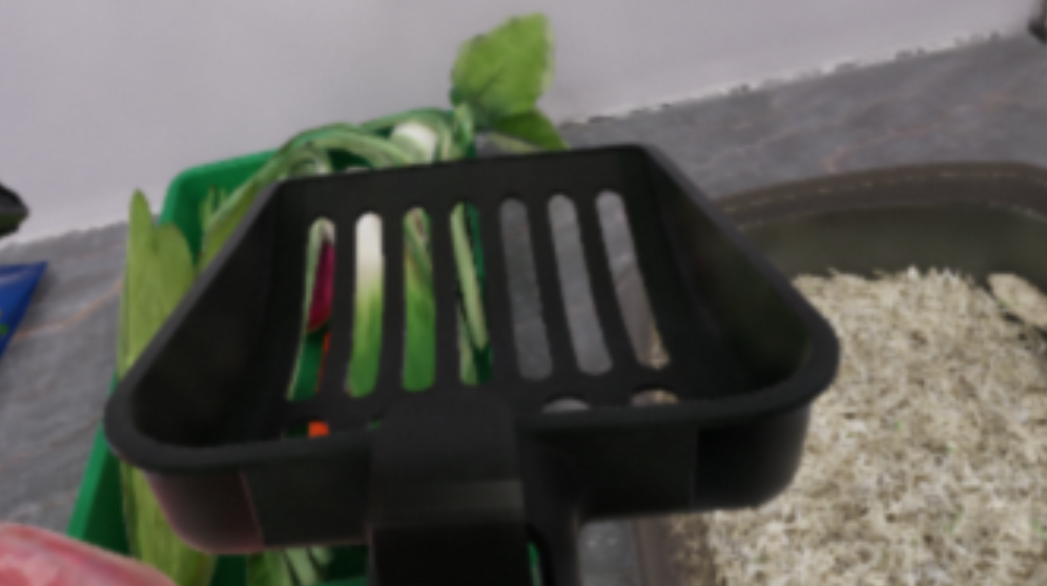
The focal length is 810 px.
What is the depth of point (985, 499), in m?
0.394
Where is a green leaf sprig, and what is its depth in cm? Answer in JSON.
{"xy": [506, 83], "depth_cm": 59.5}
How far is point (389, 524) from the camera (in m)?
0.065
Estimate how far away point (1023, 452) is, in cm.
40.8
